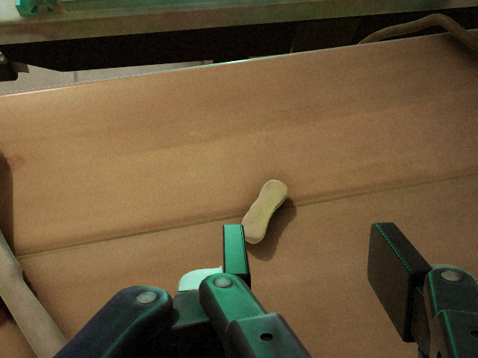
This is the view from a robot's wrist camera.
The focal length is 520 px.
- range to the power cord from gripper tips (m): 0.167
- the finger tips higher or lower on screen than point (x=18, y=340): higher
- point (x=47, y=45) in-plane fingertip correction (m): 0.180 left, 0.046 up
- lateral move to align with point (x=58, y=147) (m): 0.103 left
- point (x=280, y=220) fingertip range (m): 0.062
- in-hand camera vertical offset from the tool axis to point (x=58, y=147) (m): 0.015 up
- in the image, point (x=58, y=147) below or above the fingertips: above
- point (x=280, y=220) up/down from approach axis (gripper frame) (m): 0.015 down
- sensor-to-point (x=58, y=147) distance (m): 0.242
